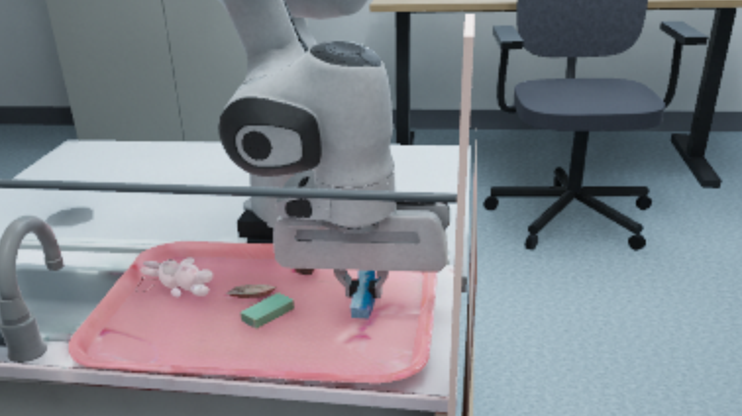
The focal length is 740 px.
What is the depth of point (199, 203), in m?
1.28
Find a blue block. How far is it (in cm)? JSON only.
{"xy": [362, 297], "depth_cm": 88.3}
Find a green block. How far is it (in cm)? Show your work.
Position in the image: (277, 309)
Edge pixels: (245, 321), (292, 298)
Size in the image = √((292 - 245)² + (321 - 298)²) = 52 px
Real size ≈ 6.7 cm
Depth = focal length × real size / size in the image = 740 × 6.7 / 52 = 95.3 cm
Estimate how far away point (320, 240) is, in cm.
84.6
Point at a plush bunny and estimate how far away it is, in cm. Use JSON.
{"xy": [169, 269], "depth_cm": 95.5}
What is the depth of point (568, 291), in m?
2.39
